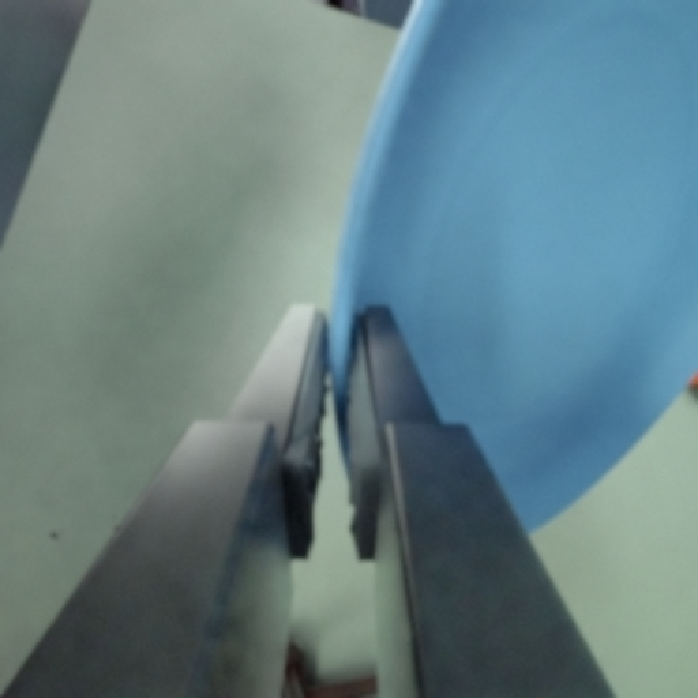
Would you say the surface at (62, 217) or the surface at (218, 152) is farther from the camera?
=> the surface at (218, 152)
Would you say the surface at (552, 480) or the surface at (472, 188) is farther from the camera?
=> the surface at (552, 480)
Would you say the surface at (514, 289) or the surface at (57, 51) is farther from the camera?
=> the surface at (57, 51)
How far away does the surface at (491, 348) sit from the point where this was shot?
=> ~113 millimetres
